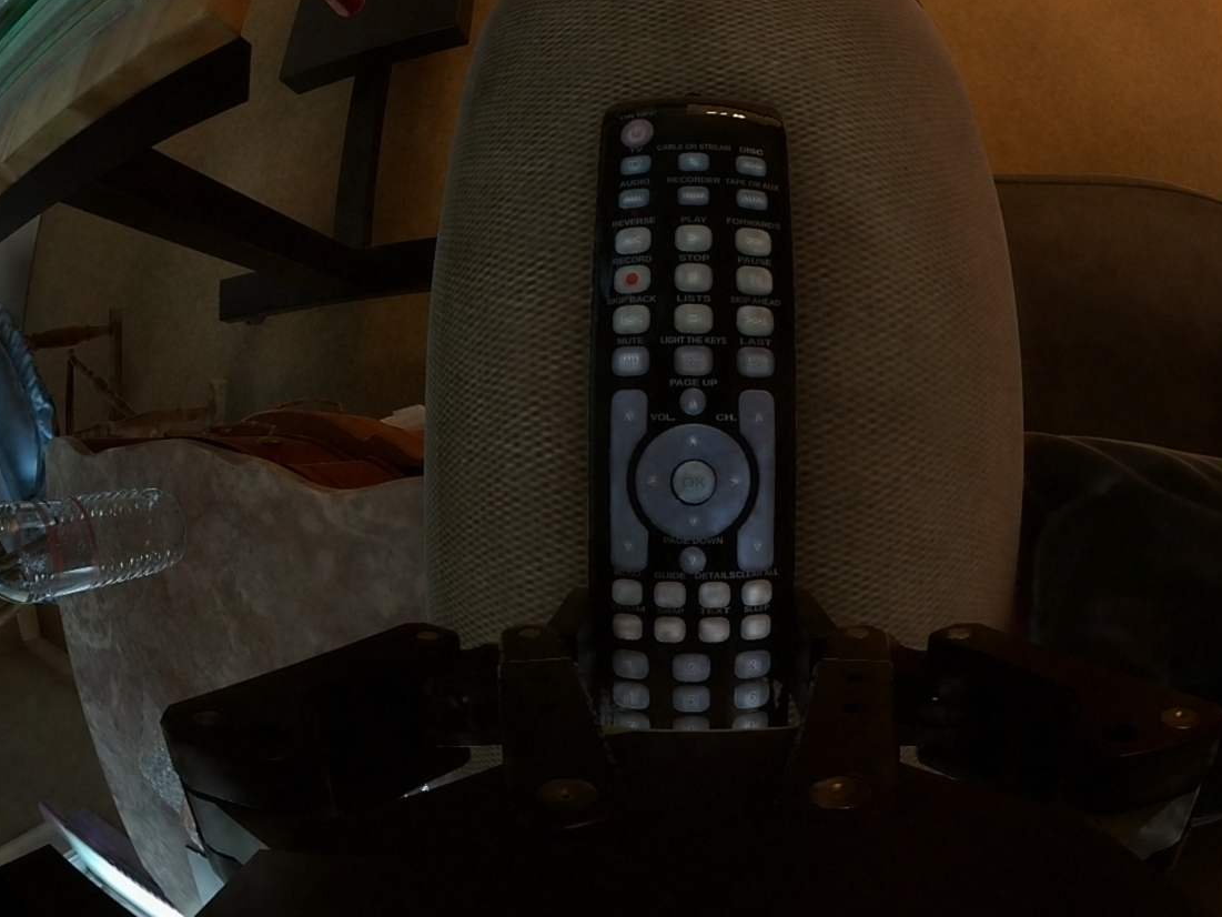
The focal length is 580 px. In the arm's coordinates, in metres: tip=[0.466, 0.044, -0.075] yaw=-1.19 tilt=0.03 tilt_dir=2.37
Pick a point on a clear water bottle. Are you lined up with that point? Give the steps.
Clear water bottle: pixel (88, 535)
Going straight down, the gripper lands at: (692, 612)
Gap right in the picture ≈ -0.378 m
Gap up in the picture ≈ -0.030 m (measured in the arm's xy plane; from this camera angle, the point appears above the landing spot)
Picture right, in the arm's axes = (cos(yaw), sin(yaw)) = (cos(-1.19), sin(-1.19)) = (0.372, -0.928)
Picture up, in the arm's axes = (-sin(yaw), cos(yaw)) = (0.928, 0.372)
Move = gap right × picture right + gap up × picture up = -0.378 × (0.372, -0.928) + (-0.030) × (0.928, 0.372) = (-0.168, 0.340) m
New position = tip + move = (0.466, 0.044) + (-0.168, 0.340) = (0.298, 0.384) m
Length of the move = √((-0.168)² + 0.340²) = 0.379 m
Lined up (within 0.02 m)? 0.379 ≥ 0.02, so no
